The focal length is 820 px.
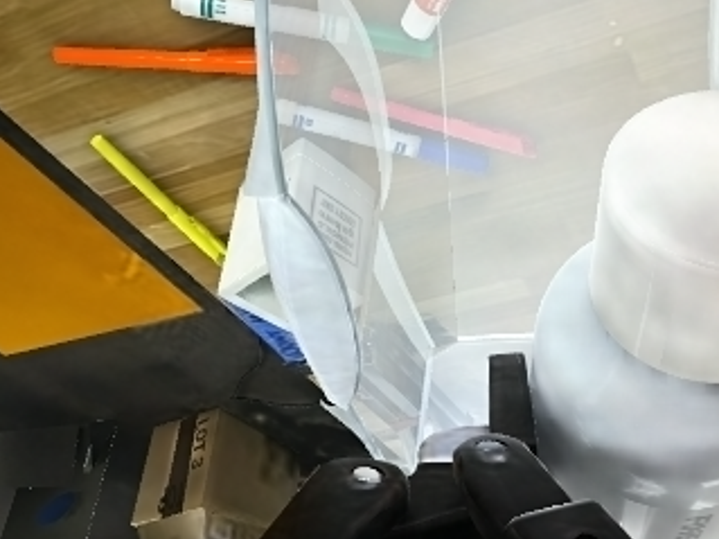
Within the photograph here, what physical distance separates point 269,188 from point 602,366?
2.84 inches

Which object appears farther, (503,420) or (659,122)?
(503,420)

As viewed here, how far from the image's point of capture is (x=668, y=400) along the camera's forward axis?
0.369 ft

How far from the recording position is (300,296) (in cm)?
18.2

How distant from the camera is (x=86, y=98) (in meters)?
0.543

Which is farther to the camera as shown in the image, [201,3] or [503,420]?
[201,3]

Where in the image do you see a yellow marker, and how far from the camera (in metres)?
[122, 165], 0.575 metres

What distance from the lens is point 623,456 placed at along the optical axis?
0.389 feet

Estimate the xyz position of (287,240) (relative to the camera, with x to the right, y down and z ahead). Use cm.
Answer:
(-1.4, -0.6, 16.8)

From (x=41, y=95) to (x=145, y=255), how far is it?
1.438m

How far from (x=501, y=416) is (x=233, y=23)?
0.396 m

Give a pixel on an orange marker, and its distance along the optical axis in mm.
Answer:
(86, 59), 506 mm

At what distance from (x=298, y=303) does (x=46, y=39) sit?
0.388m

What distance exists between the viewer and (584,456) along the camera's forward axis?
0.127 metres

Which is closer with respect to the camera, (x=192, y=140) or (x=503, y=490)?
(x=503, y=490)

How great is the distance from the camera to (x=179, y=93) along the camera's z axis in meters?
0.532

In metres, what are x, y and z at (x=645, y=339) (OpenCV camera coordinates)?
(0.039, 0.009, 0.106)

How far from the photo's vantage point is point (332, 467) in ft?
0.390

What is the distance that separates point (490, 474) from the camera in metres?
0.112
